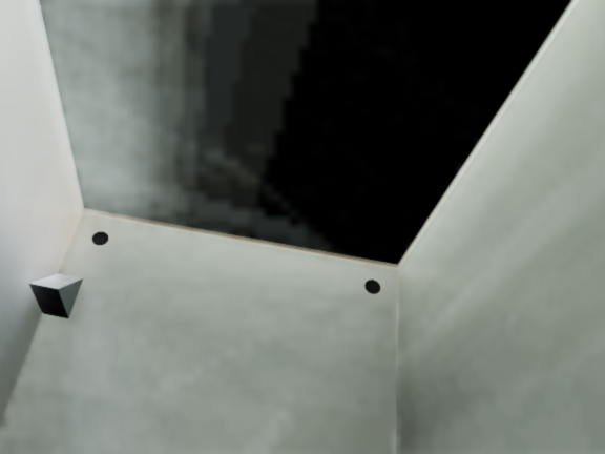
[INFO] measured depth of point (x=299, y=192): 1130mm
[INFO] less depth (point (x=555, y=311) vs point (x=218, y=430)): Point (x=555, y=311)
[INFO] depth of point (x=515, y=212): 801mm
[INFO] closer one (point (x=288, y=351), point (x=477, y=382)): Point (x=477, y=382)
